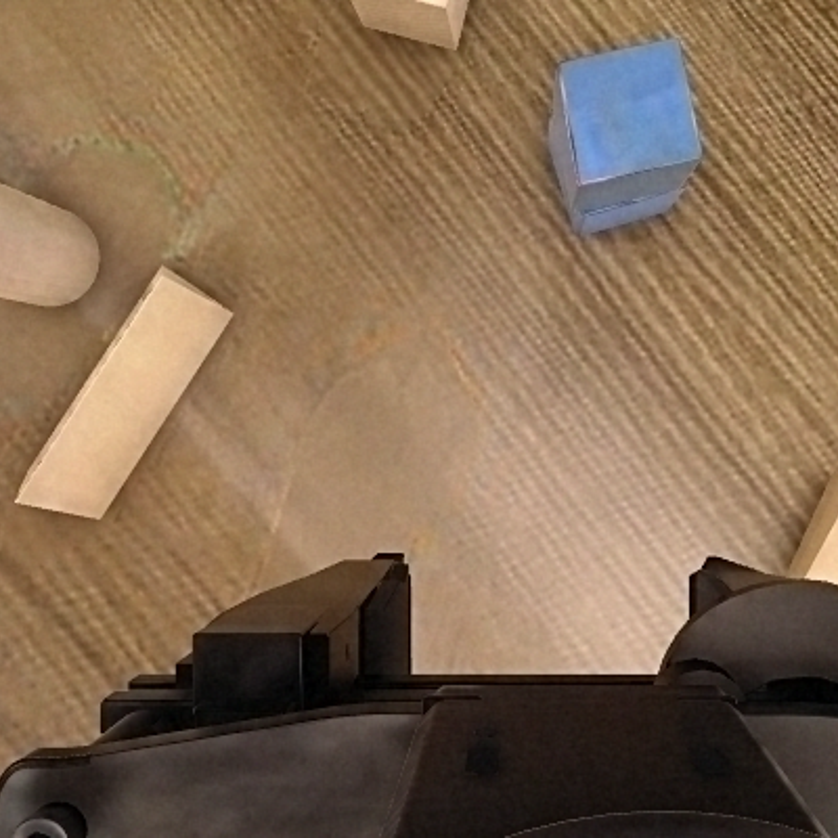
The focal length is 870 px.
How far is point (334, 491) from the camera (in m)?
0.26
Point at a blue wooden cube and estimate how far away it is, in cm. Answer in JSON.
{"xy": [660, 202], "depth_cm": 24.0}
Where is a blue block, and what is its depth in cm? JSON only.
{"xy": [610, 153], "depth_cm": 20.0}
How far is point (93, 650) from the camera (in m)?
0.26
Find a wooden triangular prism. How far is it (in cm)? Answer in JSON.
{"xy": [124, 388], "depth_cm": 24.4}
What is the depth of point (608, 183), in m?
0.20
